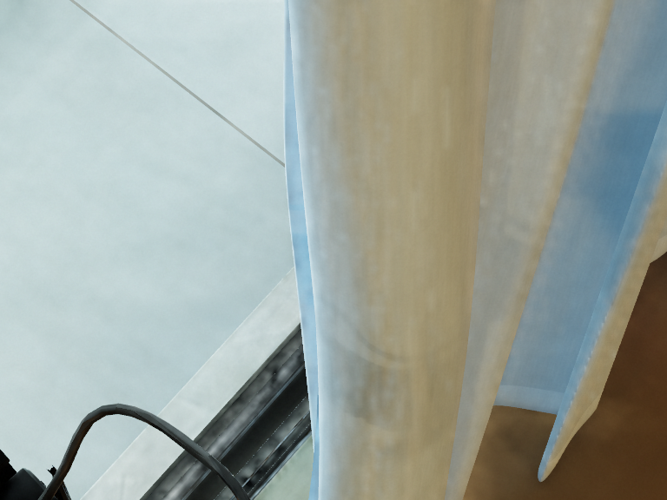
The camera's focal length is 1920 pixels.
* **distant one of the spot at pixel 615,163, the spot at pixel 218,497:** the spot at pixel 218,497
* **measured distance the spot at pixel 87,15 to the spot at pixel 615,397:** 81 cm
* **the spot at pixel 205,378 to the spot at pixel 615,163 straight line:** 78 cm
